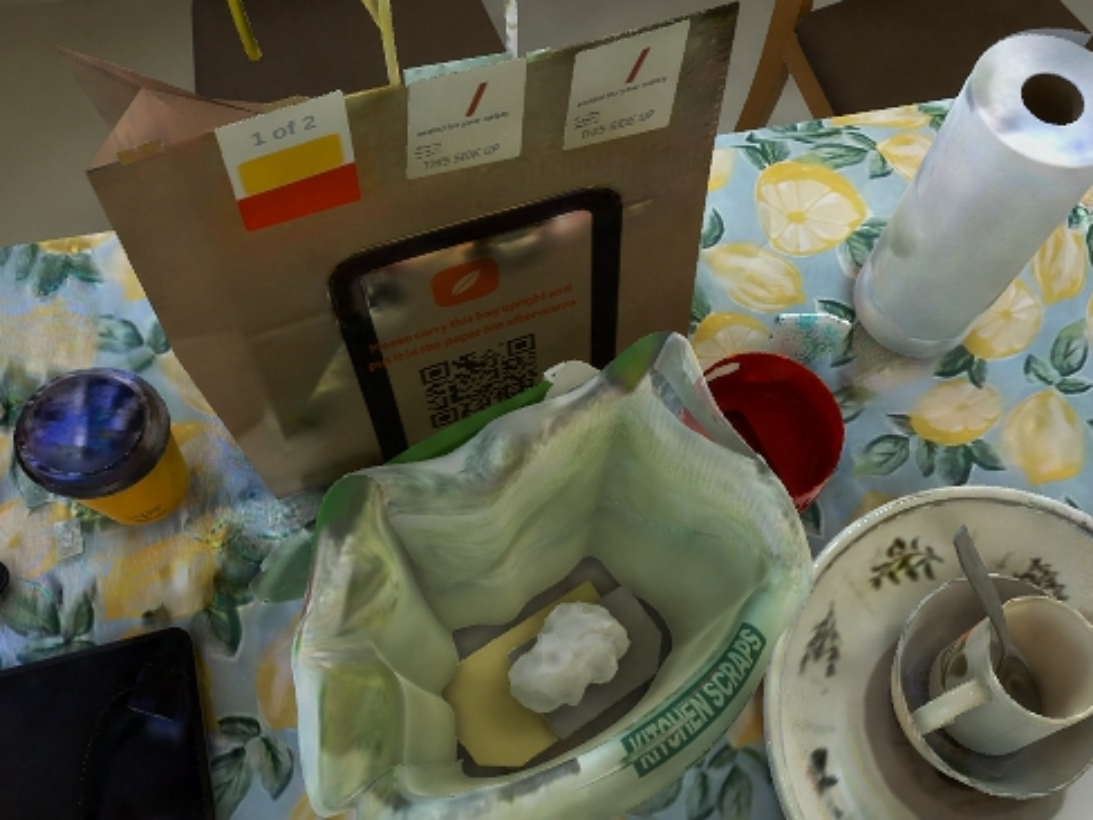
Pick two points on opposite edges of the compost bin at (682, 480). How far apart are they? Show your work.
Physical size ≈ 29.0 cm
Edge pixels: (300, 740), (783, 486)
Size in pixels = √((783 − 300)² + (740 − 486)²) = 546 px
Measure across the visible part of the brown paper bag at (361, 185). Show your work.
Physical size ≈ 34.6 cm
Edge pixels: (139, 279), (734, 29)
Size in pixels = √((734 − 139)² + (279 − 29)²) = 645 px
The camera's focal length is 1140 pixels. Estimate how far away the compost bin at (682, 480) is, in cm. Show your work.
Distance from the camera = focal length × physical size ÷ size in pixels = 1140 × 29.0 ÷ 546 = 60.5 cm
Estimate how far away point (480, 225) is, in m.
0.68
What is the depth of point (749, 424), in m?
0.89
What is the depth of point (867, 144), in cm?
103.2
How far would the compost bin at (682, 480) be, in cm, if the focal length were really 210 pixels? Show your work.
Distance from the camera = focal length × physical size ÷ size in pixels = 210 × 29.0 ÷ 546 = 11.2 cm
